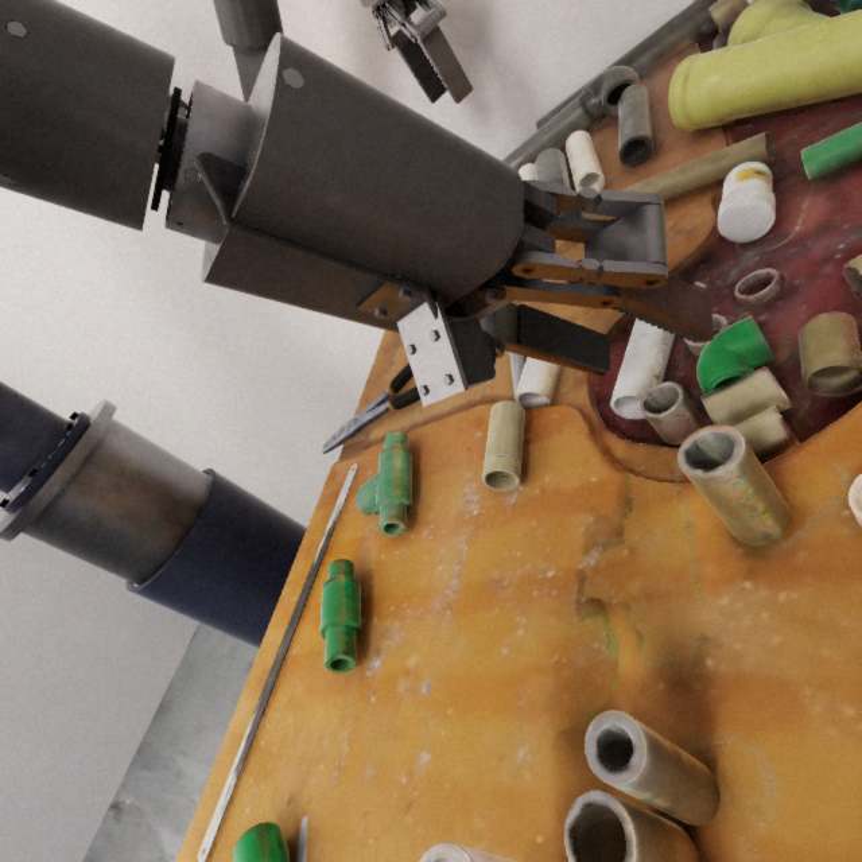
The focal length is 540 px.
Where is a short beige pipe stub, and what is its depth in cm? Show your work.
Position in the image: (822, 345)
Opposite edges: (826, 312), (834, 395)
Apparent size = √((834 − 826)² + (395 − 312)²) = 83 px
Actual size ≈ 4.1 cm
Distance = focal length × actual size / apparent size = 540 × 4.1 / 83 = 26.7 cm
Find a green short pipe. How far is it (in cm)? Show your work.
Position in the image: (842, 148)
Opposite edges: (828, 137), (842, 166)
Apparent size = √((842 − 828)² + (166 − 137)²) = 32 px
Actual size ≈ 2.0 cm
Distance = focal length × actual size / apparent size = 540 × 2.0 / 32 = 33.8 cm
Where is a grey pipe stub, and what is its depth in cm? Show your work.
Position in the image: (608, 754)
Opposite edges: (634, 797), (670, 743)
Apparent size = √((670 − 634)² + (797 − 743)²) = 65 px
Actual size ≈ 2.1 cm
Distance = focal length × actual size / apparent size = 540 × 2.1 / 65 = 17.4 cm
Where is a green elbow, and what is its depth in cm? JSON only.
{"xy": [726, 354], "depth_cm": 29.2}
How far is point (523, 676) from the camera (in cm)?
27.3
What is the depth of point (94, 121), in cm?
13.0
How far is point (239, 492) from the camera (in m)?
0.723
